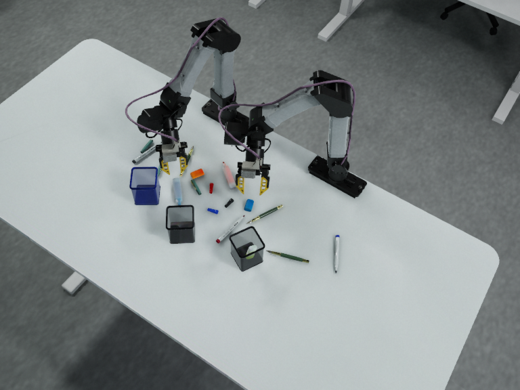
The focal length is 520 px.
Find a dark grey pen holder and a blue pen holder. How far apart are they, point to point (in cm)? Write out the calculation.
Dark grey pen holder: pixel (181, 229), depth ≈ 154.2 cm
Blue pen holder: pixel (143, 183), depth ≈ 172.9 cm
Difference across the image ≈ 20.8 cm
Depth difference = 172.9 - 154.2 = 18.7 cm
Distance = √(difference across the image² + depth difference²) = √(20.8² + 18.7²) = 28.0 cm
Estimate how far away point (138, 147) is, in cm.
182.2
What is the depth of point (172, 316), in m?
1.493
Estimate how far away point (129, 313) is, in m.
2.522
